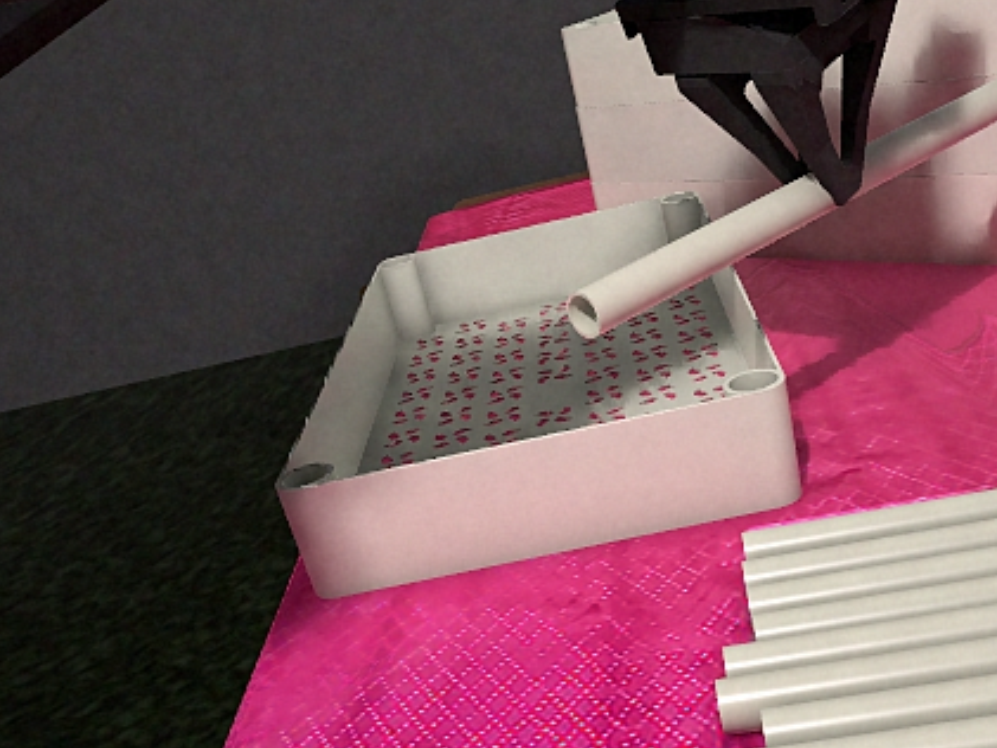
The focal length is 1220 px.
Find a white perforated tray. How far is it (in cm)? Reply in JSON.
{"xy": [541, 474], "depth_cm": 49.4}
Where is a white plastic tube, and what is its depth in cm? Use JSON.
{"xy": [702, 256], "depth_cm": 45.4}
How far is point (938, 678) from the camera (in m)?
0.362
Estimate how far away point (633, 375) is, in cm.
66.7
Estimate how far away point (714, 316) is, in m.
0.722
